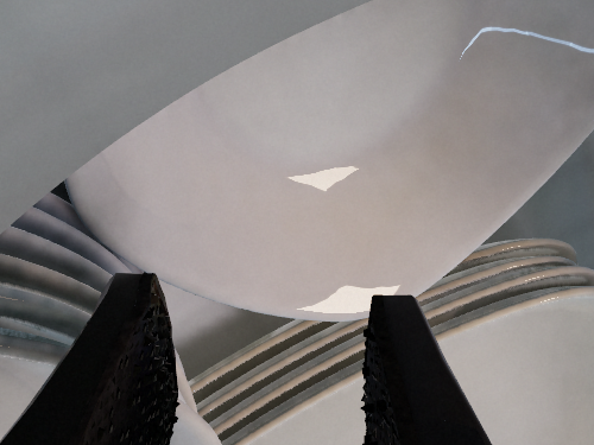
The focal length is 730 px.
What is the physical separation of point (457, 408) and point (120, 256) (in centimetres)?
9.6

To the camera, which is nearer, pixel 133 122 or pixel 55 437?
pixel 133 122

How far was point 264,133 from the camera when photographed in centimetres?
18.5

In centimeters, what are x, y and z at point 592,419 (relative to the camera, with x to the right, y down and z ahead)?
(14.2, 9.5, 34.8)

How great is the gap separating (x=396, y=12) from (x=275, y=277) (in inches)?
2.85

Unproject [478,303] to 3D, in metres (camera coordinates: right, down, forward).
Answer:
(0.064, 0.029, 0.258)

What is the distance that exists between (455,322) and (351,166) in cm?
6.1

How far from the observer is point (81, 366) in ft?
0.274

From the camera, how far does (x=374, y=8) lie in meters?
0.173

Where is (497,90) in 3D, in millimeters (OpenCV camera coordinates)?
(53, -35, 194)

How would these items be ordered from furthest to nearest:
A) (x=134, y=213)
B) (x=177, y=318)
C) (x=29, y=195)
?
(x=177, y=318), (x=134, y=213), (x=29, y=195)

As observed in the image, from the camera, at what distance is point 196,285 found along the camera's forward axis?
0.570 ft

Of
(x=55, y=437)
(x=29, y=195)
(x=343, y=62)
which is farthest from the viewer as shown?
(x=343, y=62)

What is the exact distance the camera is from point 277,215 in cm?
19.4

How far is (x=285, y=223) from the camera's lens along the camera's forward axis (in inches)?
7.66

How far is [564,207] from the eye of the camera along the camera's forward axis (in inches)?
11.05

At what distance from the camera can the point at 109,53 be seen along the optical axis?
0.80 inches

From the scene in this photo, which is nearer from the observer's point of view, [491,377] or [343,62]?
[343,62]

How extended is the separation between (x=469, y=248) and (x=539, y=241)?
0.155 ft

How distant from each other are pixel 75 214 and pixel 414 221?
9.5 centimetres

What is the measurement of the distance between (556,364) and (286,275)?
16.6 centimetres

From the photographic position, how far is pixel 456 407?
3.13 inches
